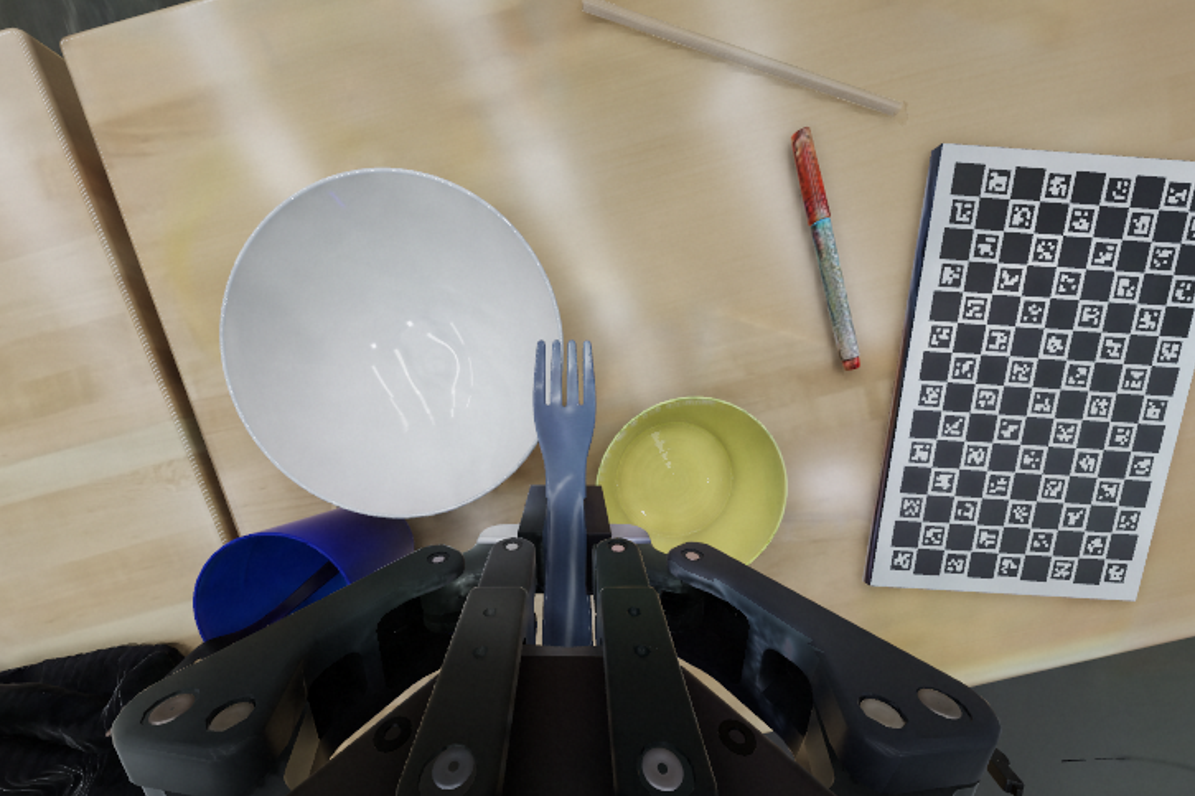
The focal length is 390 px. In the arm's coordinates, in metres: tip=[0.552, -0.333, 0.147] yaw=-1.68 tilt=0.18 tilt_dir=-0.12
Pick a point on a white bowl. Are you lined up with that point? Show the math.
White bowl: at (391, 409)
Where the gripper would land: (569, 458)
Error right in the picture ~ -0.119 m
Error up in the picture ~ 0.035 m
Picture right, in the arm's axes = (cos(yaw), sin(yaw)) = (cos(-1.68), sin(-1.68)) = (-0.109, -0.994)
Picture up, in the arm's axes = (-sin(yaw), cos(yaw)) = (0.994, -0.109)
Move = error right * picture right + error up * picture up = -0.119 * (-0.109, -0.994) + 0.035 * (0.994, -0.109) = (0.048, 0.114) m
New position = tip + move = (0.552, -0.333) + (0.048, 0.114) = (0.600, -0.219) m
Distance to move = sqrt(0.048**2 + 0.114**2) = 0.124 m
Lined up (within 0.02 m)? 0.124 >= 0.02, so no
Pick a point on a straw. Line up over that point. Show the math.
Straw: at (740, 55)
Where the gripper would land: (569, 458)
Error right in the picture ~ 0.109 m
Error up in the picture ~ 0.257 m
Picture right, in the arm's axes = (cos(yaw), sin(yaw)) = (cos(-1.68), sin(-1.68)) = (-0.109, -0.994)
Picture up, in the arm's axes = (-sin(yaw), cos(yaw)) = (0.994, -0.109)
Move = error right * picture right + error up * picture up = 0.109 * (-0.109, -0.994) + 0.257 * (0.994, -0.109) = (0.244, -0.136) m
New position = tip + move = (0.552, -0.333) + (0.244, -0.136) = (0.796, -0.469) m
Distance to move = sqrt(0.244**2 + (-0.136)**2) = 0.279 m
Lined up to begin with (within 0.02 m)? 0.279 >= 0.02, so no
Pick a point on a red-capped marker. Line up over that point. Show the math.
Red-capped marker: at (844, 327)
Where the gripper would land: (569, 458)
Error right in the picture ~ 0.186 m
Error up in the picture ~ 0.091 m
Picture right, in the arm's axes = (cos(yaw), sin(yaw)) = (cos(-1.68), sin(-1.68)) = (-0.109, -0.994)
Picture up, in the arm's axes = (-sin(yaw), cos(yaw)) = (0.994, -0.109)
Move = error right * picture right + error up * picture up = 0.186 * (-0.109, -0.994) + 0.091 * (0.994, -0.109) = (0.070, -0.195) m
New position = tip + move = (0.552, -0.333) + (0.070, -0.195) = (0.622, -0.528) m
Distance to move = sqrt(0.070**2 + (-0.195)**2) = 0.207 m
Lined up to begin with (within 0.02 m)? 0.207 >= 0.02, so no
